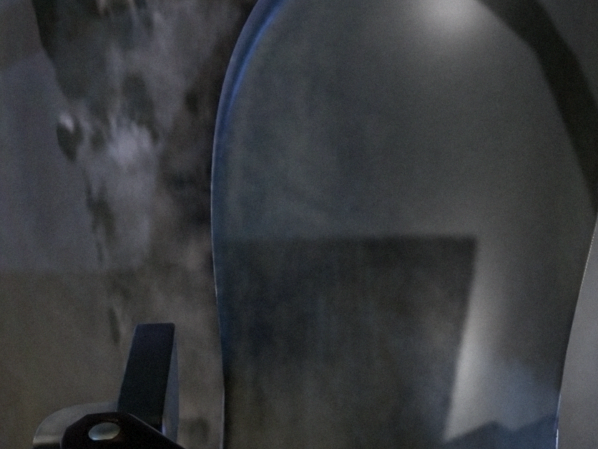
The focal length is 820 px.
Input: The point at 451,238: less than 0.092 m from camera?
Output: no
Input: Depth reading at the point at 315,221? No need to be exact.
Output: approx. 0.14 m
Input: What's farther from the viewpoint: the point at 214,403 or the point at 243,143?
Output: the point at 214,403
Input: Quick check: how far is the point at 214,403 from the point at 315,221? No need to be exact.
Output: approx. 0.08 m
